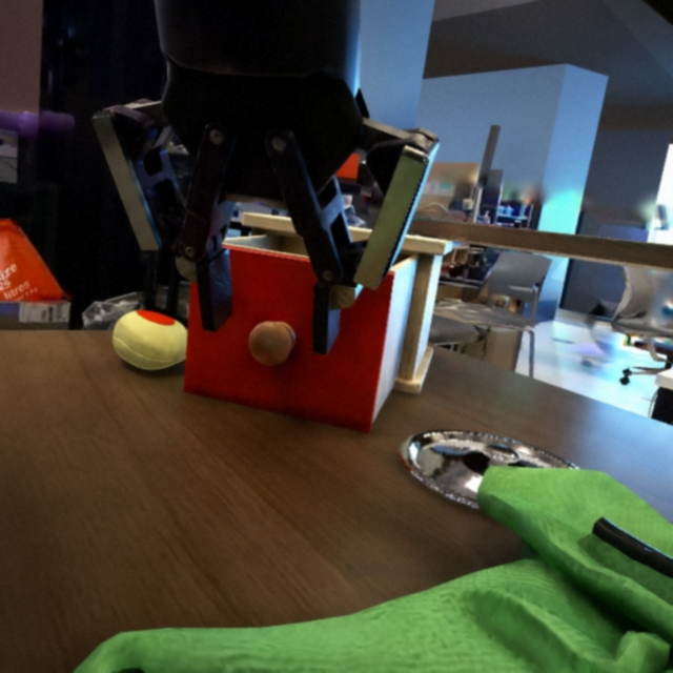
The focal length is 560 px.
Camera-to-point at <399, 623> range, in millimeters?
137 mm

Can you estimate how far the pale yellow ball located at <155, 346> is from the point at <412, 384>, in millimeters?
176 mm

depth from camera for the pale yellow ball located at <155, 346>
In millimeters, please.
348 mm

Estimate depth: the point at <247, 95>. In millimeters, please.
209 mm

